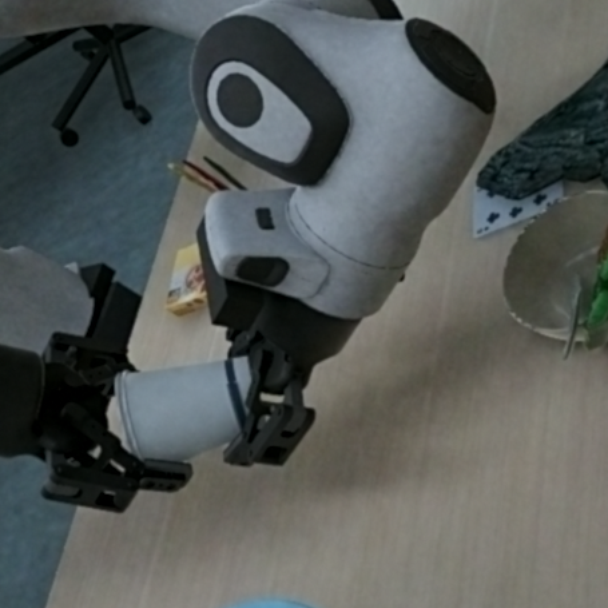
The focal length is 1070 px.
<question>Which is nearer to the camera, would you say: the paper cup at <173, 432> or the green snack bag at <605, 293>?
1: the green snack bag
2: the paper cup</question>
<answer>1</answer>
<question>How far back from the lens is the surface at <353, 282>?
1: 26.2 in
2: 10.6 in
3: 16.6 in
4: 6.7 in</question>
<answer>1</answer>
<question>i need the depth for the surface at <599, 446>
1: 28.4 in
2: 13.6 in</question>
<answer>1</answer>
